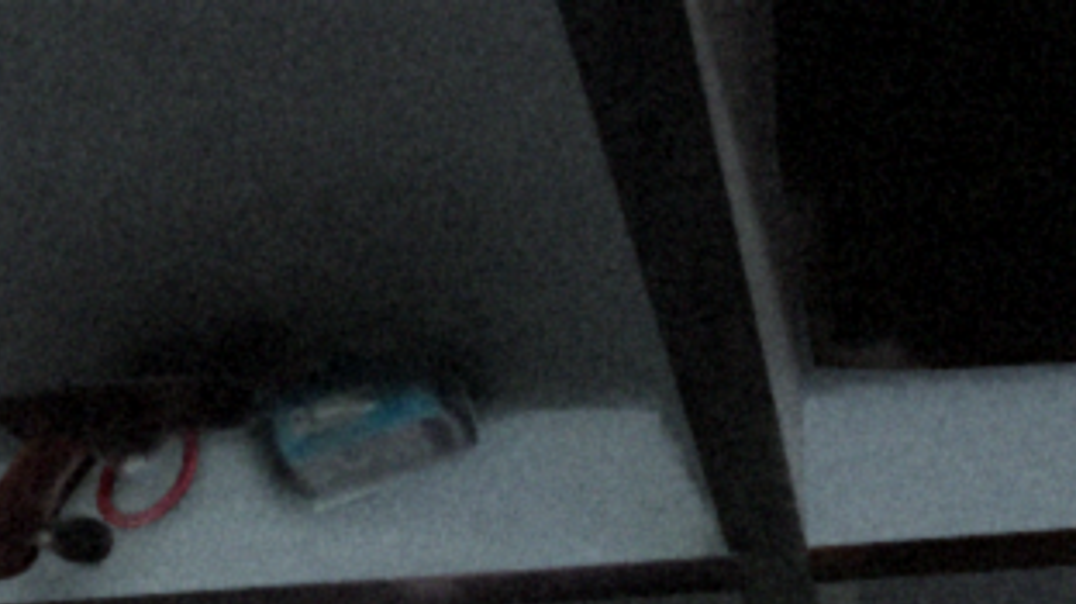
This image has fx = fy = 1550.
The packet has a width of 4.9cm.
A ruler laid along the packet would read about 6.9cm.
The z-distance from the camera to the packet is 53.4cm.
